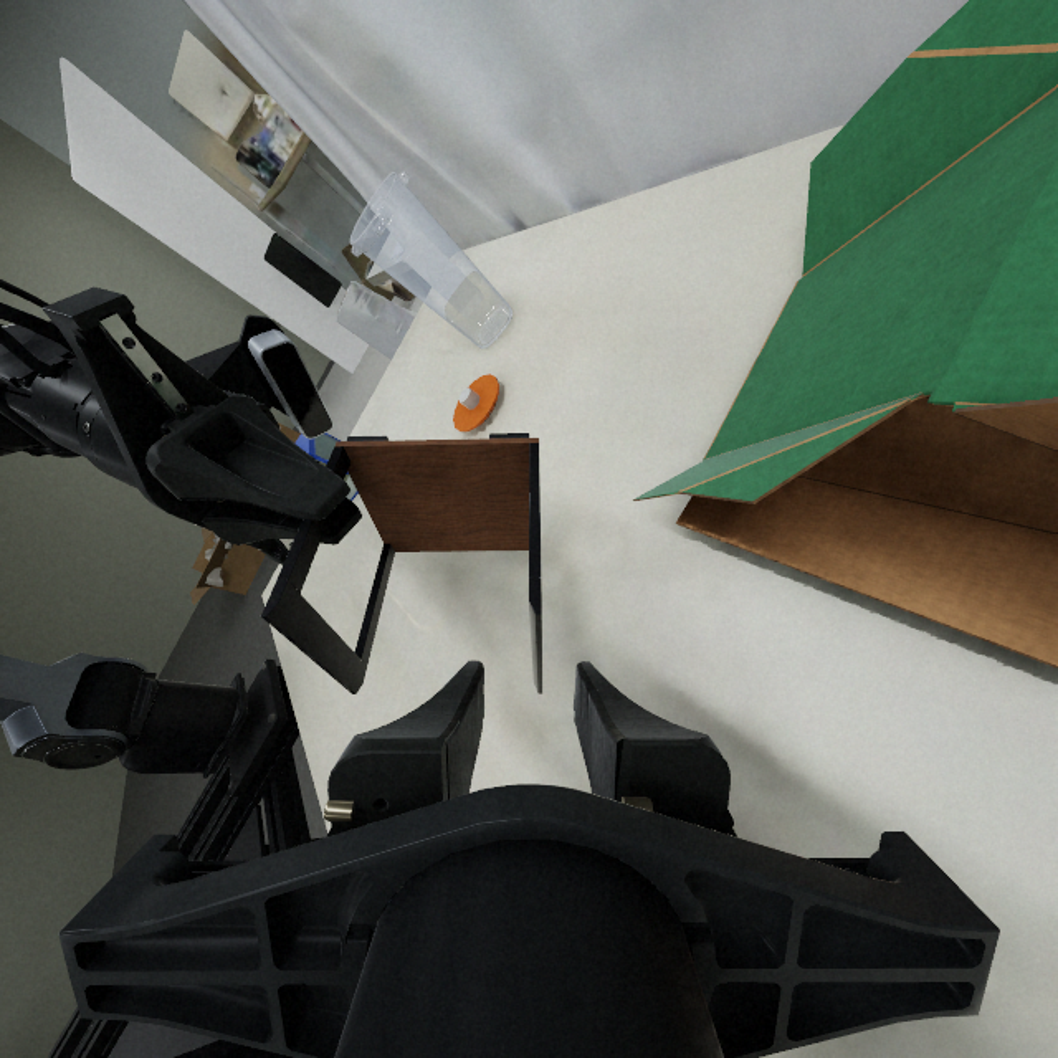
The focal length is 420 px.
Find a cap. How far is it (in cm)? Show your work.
Location: (476, 409)
Endpoints: (461, 433), (490, 374)
Span in pixels = sqrt((490 - 461)^2 + (433 - 374)^2) = 66 px
True span ≈ 7.4 cm
Distance from the camera = focal length * true span / span in pixels = 420 * 7.4 / 66 = 47.1 cm
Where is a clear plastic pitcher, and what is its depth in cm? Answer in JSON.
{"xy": [379, 237], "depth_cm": 40.2}
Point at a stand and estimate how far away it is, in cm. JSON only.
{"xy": [424, 483], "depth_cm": 23.9}
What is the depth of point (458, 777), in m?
0.111
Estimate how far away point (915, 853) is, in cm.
8.6
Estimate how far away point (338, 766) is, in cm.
9.1
